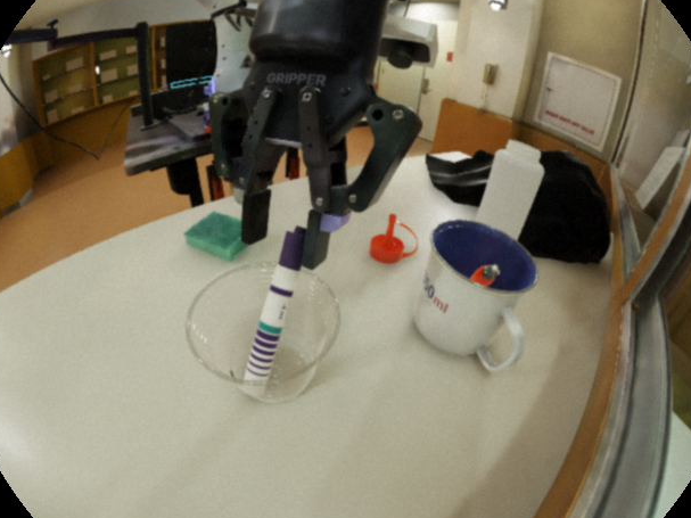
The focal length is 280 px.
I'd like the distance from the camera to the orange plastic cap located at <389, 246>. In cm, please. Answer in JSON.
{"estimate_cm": 32.8}
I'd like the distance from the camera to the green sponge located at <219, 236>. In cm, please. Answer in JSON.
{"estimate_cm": 31.1}
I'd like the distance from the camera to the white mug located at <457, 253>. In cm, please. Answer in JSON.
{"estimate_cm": 26.1}
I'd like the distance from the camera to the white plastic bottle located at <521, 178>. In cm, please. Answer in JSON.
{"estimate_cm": 21.1}
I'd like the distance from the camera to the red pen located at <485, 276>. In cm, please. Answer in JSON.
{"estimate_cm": 16.5}
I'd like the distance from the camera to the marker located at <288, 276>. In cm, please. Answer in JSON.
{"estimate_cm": 17.8}
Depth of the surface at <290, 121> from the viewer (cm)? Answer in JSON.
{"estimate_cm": 14.0}
